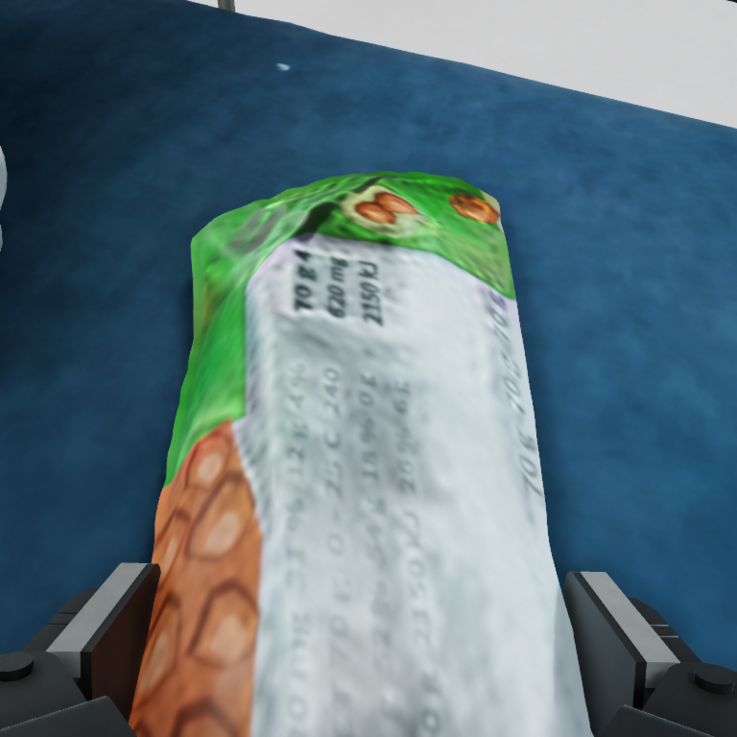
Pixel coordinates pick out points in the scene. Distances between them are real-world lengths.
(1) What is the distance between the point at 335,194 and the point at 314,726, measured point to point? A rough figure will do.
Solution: 0.13 meters
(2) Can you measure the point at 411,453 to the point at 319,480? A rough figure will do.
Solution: 0.02 meters
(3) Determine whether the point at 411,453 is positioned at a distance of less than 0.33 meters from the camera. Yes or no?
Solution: Yes
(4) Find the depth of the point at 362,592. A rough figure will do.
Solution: 0.13 meters
